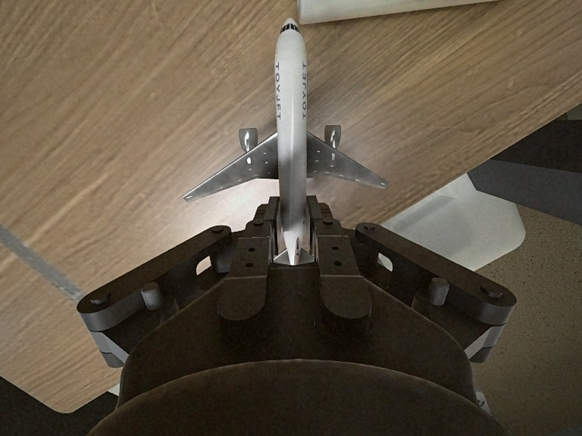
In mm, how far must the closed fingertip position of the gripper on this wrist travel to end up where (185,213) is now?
159

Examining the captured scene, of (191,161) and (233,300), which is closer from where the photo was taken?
(233,300)

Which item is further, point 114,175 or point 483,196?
point 483,196

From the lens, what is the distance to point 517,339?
140.9 centimetres

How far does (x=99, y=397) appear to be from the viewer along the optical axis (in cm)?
135.2

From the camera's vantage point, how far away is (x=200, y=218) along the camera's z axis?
10.36 inches

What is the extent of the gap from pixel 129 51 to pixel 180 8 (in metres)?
0.058

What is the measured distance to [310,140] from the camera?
13.5cm

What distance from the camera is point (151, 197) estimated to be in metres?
0.256

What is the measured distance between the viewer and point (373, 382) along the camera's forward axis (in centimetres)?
2.6

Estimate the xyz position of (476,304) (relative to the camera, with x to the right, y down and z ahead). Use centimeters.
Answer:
(5.4, 2.5, 7.0)

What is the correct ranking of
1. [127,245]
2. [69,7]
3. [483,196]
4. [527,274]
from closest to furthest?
1. [69,7]
2. [127,245]
3. [483,196]
4. [527,274]

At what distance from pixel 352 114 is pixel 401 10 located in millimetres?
78

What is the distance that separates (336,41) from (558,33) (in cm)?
18.3

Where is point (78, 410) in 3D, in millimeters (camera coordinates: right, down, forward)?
(-1109, 1006, 1256)

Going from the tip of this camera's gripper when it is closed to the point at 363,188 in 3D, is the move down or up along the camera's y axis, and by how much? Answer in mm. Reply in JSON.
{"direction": "up", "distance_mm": 28}

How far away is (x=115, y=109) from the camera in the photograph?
0.227 m

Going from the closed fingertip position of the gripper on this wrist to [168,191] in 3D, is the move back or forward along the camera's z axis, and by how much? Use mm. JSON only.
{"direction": "forward", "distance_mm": 100}

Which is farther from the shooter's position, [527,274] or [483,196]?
[527,274]

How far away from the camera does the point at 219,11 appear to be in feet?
0.653

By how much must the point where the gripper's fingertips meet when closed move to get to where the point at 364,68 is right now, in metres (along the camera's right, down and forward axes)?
(0.063, -0.129, 0.058)

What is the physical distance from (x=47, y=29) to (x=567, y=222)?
1.812 m

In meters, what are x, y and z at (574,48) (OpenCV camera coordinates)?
(0.239, -0.143, 0.203)

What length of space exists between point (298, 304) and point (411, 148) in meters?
0.220

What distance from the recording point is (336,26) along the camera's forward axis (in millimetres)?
201

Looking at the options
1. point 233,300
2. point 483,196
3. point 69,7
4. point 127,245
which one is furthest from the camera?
point 483,196

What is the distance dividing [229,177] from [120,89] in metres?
0.171
